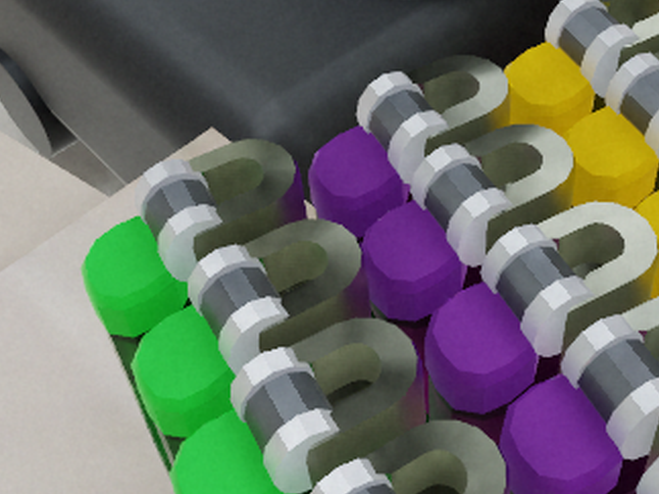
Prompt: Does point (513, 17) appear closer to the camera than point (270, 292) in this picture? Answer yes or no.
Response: no

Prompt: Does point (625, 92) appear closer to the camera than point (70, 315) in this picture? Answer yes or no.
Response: yes

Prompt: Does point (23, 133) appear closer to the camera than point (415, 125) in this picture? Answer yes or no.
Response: no

